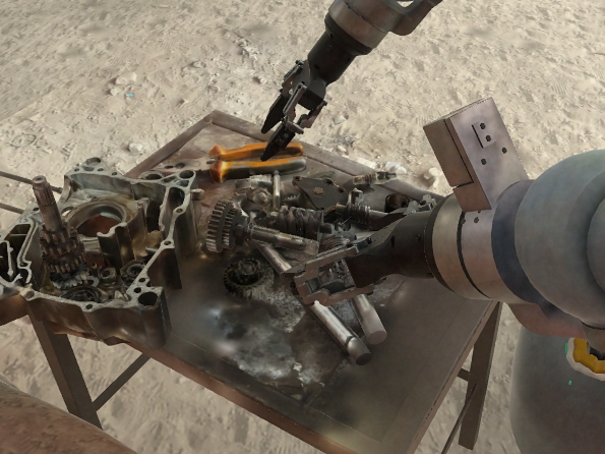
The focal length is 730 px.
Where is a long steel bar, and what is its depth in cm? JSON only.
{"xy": [341, 334], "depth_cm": 73.8}
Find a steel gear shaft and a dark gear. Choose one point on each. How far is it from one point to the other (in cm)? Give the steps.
Steel gear shaft: at (241, 230), depth ≈ 82.4 cm
Dark gear: at (248, 270), depth ≈ 81.9 cm
Gap in the image plane ≈ 4.5 cm
Depth gap = 82.4 - 81.9 = 0.5 cm
Total distance = √(gap in the image plane² + depth gap²) = √(4.5² + 0.5²) = 4.5 cm
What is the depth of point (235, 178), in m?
0.955
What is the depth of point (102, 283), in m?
0.790
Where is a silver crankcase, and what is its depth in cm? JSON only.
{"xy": [127, 280], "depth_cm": 79.2}
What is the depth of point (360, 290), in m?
0.537
